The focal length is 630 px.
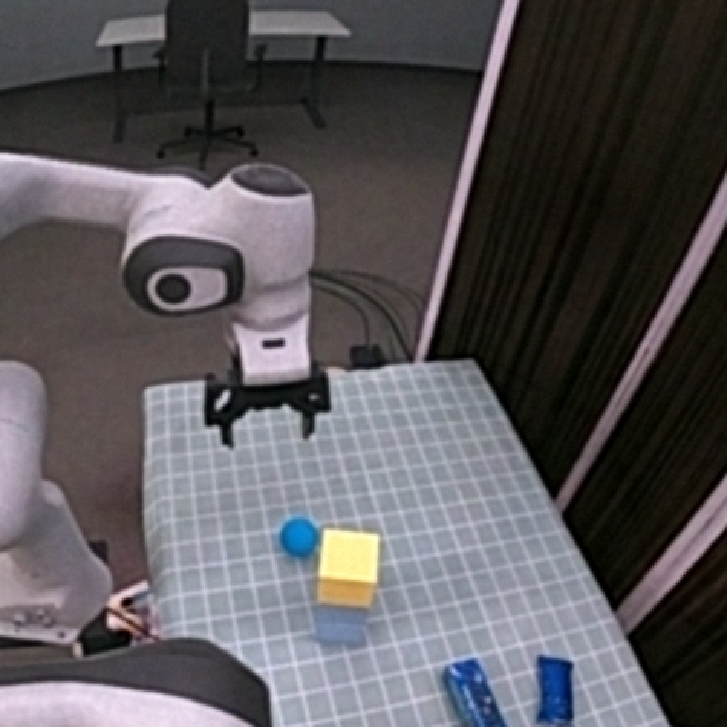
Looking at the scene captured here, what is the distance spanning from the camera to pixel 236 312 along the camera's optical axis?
1.969ft

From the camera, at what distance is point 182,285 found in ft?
1.766

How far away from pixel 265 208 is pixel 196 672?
0.383m

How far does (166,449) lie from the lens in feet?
3.701

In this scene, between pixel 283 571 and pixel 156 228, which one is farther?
pixel 283 571

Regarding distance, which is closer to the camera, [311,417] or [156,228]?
[156,228]

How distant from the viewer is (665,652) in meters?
1.127

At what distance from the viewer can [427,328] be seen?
1380 millimetres

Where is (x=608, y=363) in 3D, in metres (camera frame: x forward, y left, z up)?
(1.382, -0.557, 0.013)

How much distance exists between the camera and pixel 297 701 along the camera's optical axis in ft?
2.627

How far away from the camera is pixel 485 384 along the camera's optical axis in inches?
53.34

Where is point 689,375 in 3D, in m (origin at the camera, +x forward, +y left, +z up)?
(1.110, -0.622, -0.003)

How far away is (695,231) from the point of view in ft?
3.707

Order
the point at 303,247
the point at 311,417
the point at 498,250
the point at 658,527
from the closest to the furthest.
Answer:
the point at 303,247 → the point at 311,417 → the point at 658,527 → the point at 498,250

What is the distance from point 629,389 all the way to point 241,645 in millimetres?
1033

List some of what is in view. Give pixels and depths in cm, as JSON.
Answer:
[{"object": "yellow cube", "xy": [345, 548], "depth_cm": 76.9}, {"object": "long blue box", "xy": [482, 718], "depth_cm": 75.2}]

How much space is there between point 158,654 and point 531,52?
1.042 meters

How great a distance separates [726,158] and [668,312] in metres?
0.367
